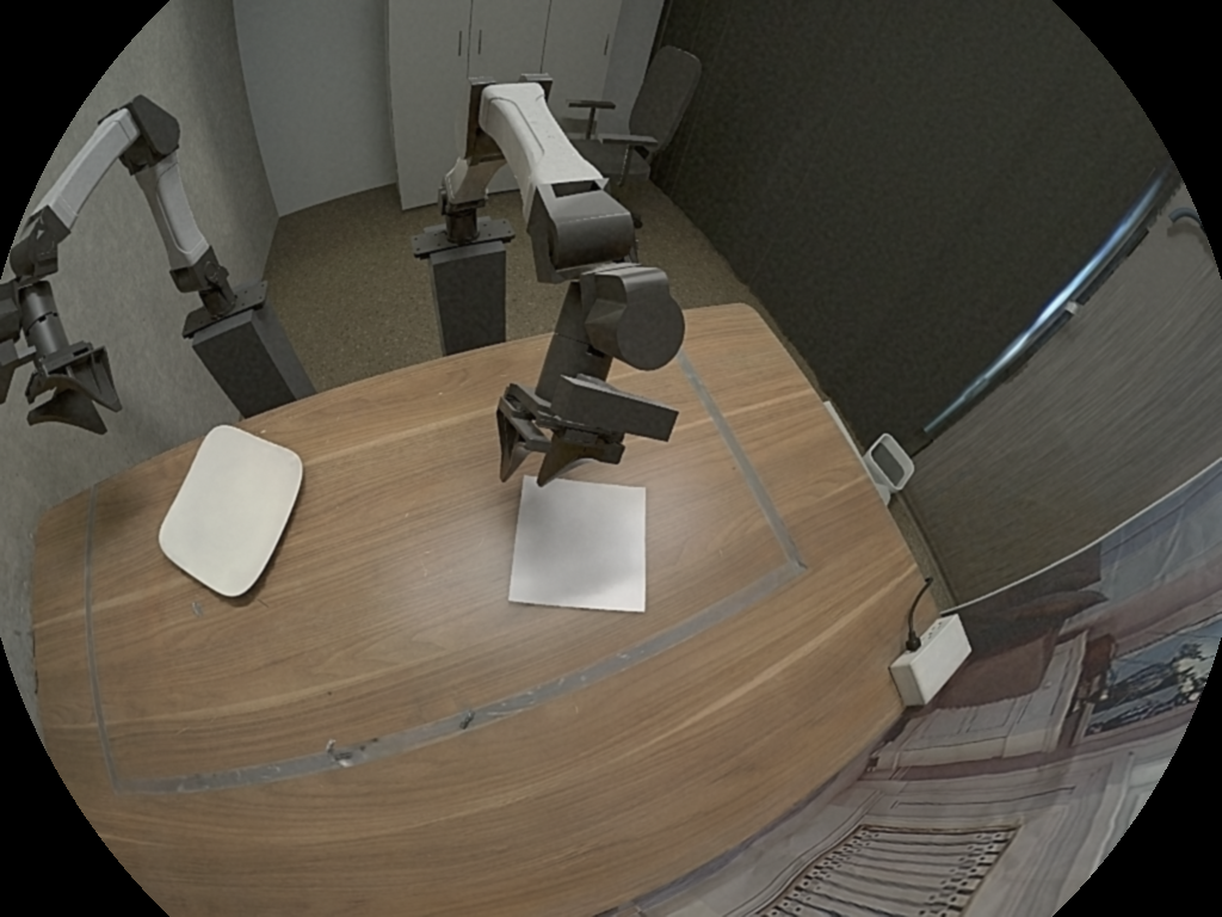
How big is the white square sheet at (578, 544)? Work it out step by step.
Real size ~ 15.2 cm
Edges: (515, 538), (645, 551)
Size in pixels = sqrt((645 - 515)**2 + (551 - 538)**2) = 131 px
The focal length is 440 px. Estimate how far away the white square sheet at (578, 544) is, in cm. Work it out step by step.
Depth = focal length * real size / size in pixels = 440 * 15.2 / 131 = 51.1 cm
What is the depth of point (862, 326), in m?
1.630
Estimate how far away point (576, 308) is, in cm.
34.1
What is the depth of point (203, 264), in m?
0.452
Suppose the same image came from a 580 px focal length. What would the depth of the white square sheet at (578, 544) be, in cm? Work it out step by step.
Depth = focal length * real size / size in pixels = 580 * 15.2 / 131 = 67.3 cm
